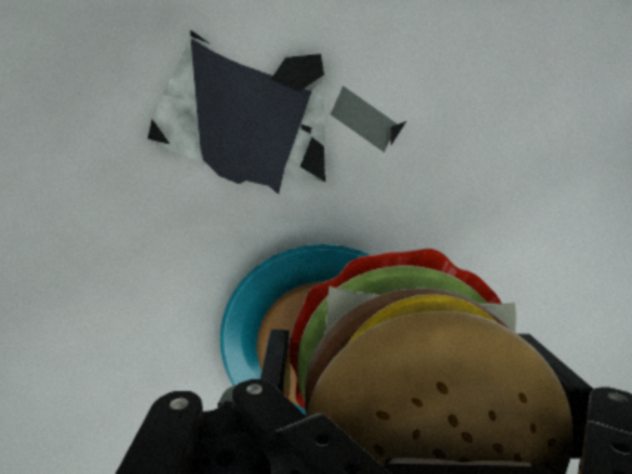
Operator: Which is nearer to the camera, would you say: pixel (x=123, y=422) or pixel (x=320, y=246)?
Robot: Pixel (x=320, y=246)
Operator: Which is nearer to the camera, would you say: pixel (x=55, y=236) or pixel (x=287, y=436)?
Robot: Pixel (x=287, y=436)
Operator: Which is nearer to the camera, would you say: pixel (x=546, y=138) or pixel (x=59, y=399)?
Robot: Pixel (x=546, y=138)
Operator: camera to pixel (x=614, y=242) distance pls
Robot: About 20.3 centimeters
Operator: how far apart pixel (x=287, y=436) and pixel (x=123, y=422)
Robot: About 18.3 centimeters
